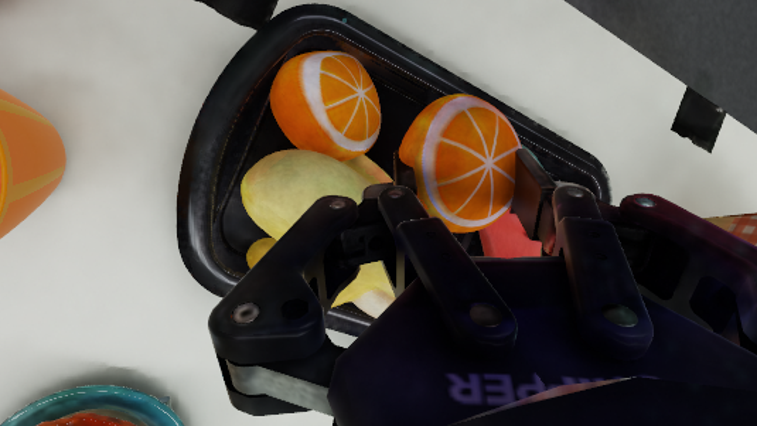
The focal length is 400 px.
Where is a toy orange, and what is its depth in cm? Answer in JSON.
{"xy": [456, 180], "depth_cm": 14.6}
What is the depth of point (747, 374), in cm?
7.1
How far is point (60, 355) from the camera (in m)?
0.20
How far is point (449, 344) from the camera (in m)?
0.08
